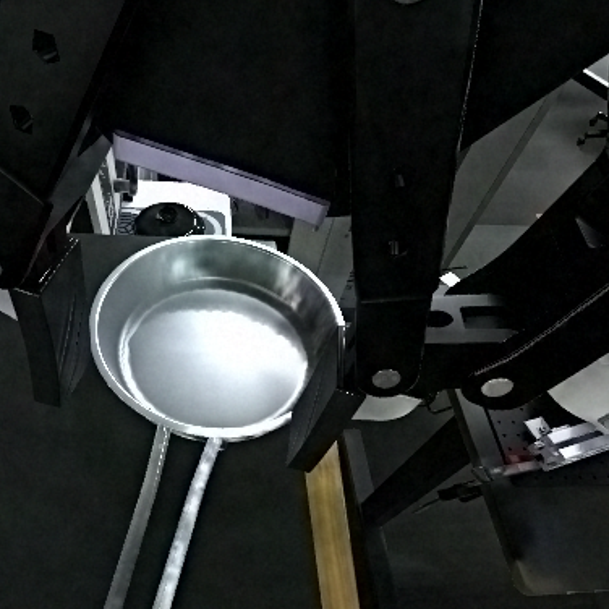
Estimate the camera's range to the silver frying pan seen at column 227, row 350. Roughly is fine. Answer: 9 inches
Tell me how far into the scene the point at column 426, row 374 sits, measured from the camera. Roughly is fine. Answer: 4 inches
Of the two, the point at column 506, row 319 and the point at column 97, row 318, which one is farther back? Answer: the point at column 97, row 318
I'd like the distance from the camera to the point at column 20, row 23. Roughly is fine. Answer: 2 inches
